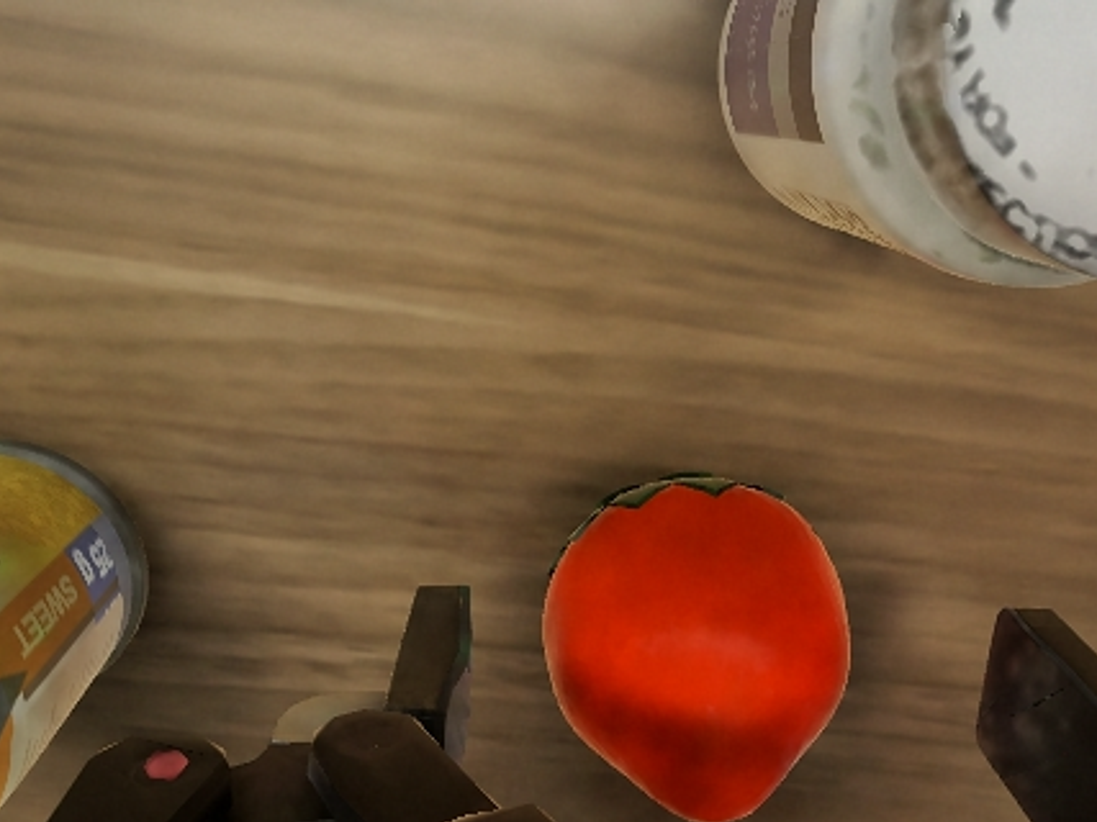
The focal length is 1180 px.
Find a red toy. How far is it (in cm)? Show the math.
Pixel: (738, 666)
Edges: (576, 529), (819, 731)
Size in pixels = √((819 − 576)² + (731 − 529)²) = 316 px
Actual size ≈ 4.2 cm
Distance = focal length × actual size / size in pixels = 1180 × 4.2 / 316 = 15.7 cm
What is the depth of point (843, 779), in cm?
20.5
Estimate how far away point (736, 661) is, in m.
0.150
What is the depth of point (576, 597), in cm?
16.1
